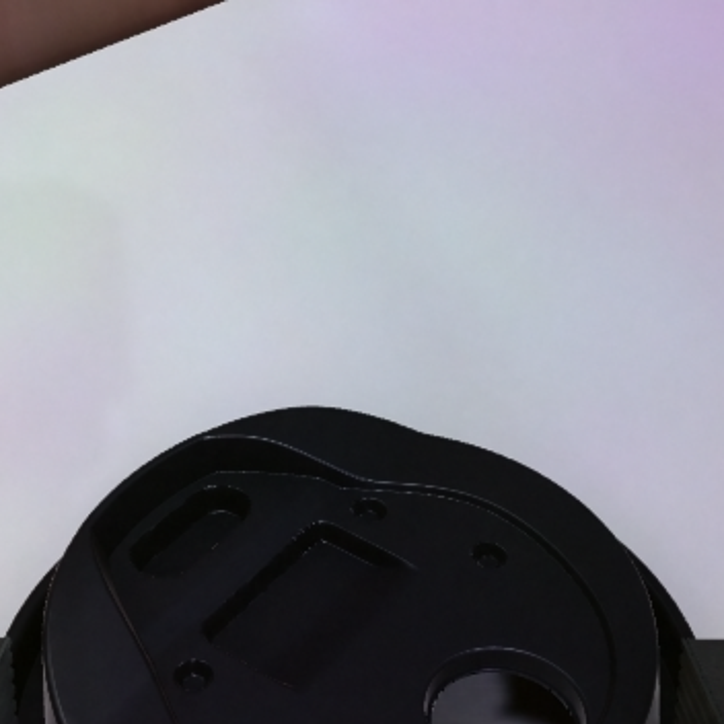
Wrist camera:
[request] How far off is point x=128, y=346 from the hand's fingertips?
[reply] Distance from the fingertips to point x=128, y=346: 11.1 centimetres.
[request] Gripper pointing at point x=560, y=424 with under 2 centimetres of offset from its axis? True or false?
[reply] false
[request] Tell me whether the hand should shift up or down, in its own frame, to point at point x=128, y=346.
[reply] Move the gripper up.
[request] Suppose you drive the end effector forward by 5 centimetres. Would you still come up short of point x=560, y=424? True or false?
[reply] true
